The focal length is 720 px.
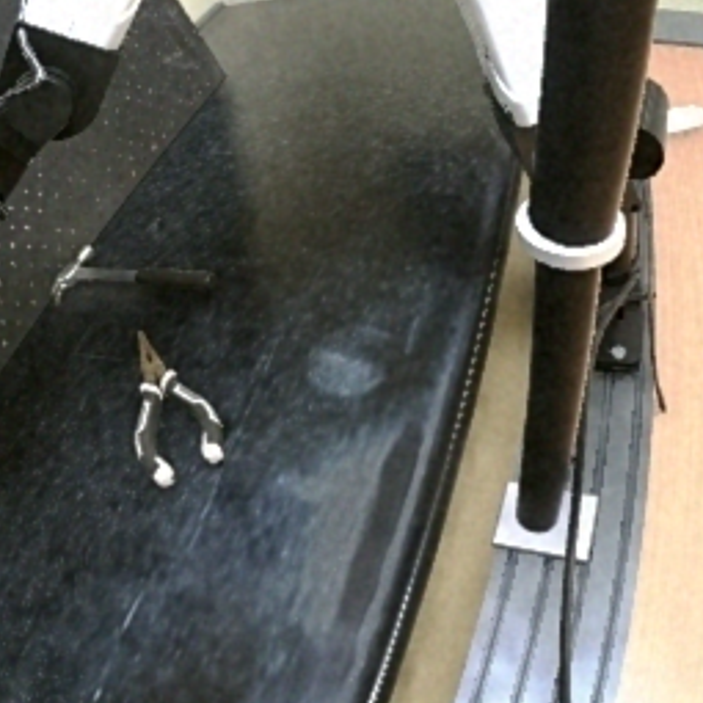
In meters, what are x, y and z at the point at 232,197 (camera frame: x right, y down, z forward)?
(-0.111, -0.151, 0.680)

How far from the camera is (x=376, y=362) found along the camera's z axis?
49.1 centimetres

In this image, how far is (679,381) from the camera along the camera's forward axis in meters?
0.456

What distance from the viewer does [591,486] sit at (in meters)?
0.393

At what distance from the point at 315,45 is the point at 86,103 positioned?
0.639 meters

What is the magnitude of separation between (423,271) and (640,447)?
21.8 cm

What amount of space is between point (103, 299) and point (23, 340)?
83mm

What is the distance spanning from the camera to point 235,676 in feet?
1.154

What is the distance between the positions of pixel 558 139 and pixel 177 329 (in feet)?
1.336

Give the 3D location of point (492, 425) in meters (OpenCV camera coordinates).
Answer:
(0.105, 0.053, 0.523)

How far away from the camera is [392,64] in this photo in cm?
81.9

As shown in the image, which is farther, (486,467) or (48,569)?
(486,467)

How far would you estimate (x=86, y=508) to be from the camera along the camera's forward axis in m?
0.451

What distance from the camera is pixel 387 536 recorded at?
39.8 centimetres

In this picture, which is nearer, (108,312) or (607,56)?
(607,56)

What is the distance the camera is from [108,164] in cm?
70.7

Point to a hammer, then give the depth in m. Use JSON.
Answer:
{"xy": [75, 266], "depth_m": 0.635}
